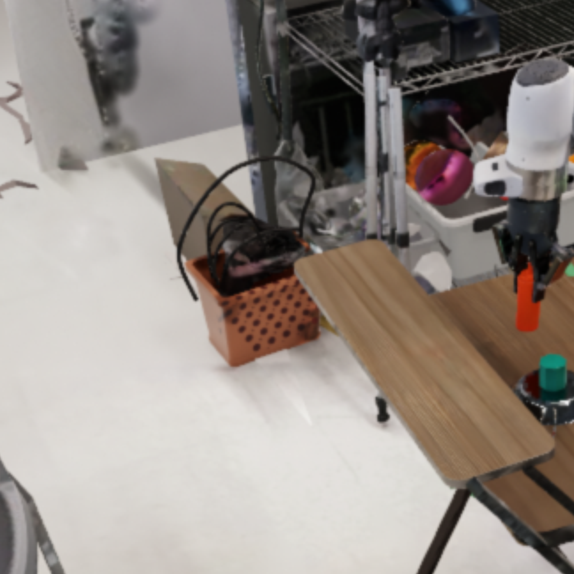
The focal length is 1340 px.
Query: Estimate the camera's range to the spot at pixel (514, 128). Give it in m. Answer in JSON.
Result: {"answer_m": 1.81}
Query: Of the cable basket seen at (282, 314) and the spot at pixel (511, 218), which one is farther from the camera? Answer in JSON.
Result: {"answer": "cable basket seen at (282, 314)"}
Query: Camera-to-spot at pixel (566, 569) range in m? Answer in JSON.
Result: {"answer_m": 1.69}
Query: Estimate how far from the lens the spot at pixel (553, 199) is. Give it in m. Answer in JSON.
Result: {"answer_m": 1.87}
